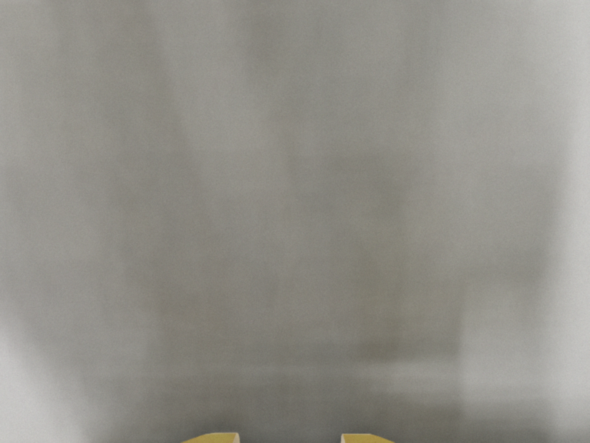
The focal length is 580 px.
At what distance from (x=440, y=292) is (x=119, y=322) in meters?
0.06

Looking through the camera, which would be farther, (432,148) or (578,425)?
(578,425)

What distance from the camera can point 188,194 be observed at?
0.10 meters

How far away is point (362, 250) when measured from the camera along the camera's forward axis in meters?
0.10

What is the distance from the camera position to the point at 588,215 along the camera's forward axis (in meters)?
0.10

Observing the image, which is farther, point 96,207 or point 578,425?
point 578,425

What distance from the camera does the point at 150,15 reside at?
0.09m

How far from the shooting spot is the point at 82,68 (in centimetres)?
8.9

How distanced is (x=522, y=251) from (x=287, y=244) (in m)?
0.04

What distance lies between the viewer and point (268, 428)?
120mm

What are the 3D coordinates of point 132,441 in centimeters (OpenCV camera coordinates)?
(-3.4, 4.6, 12.2)

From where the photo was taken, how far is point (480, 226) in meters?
0.10

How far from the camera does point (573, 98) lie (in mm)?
90

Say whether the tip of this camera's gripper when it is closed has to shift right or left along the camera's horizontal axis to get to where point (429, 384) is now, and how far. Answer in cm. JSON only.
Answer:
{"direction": "right", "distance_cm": 2.8}

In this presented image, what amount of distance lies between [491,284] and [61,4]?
0.09 meters

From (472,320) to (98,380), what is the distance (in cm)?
7.4

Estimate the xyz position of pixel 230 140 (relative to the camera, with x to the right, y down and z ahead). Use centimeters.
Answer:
(-1.0, -1.3, 9.3)

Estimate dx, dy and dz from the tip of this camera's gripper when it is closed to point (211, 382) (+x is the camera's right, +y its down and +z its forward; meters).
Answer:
(-0.015, -0.006, 0.022)

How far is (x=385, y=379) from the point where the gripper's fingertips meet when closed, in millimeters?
30

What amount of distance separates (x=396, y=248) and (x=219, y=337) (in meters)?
0.04

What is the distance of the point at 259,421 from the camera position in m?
0.12

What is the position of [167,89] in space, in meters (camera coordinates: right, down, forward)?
(-0.020, -0.021, 0.090)

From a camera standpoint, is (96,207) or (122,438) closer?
(96,207)

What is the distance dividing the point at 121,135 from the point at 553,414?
0.329ft
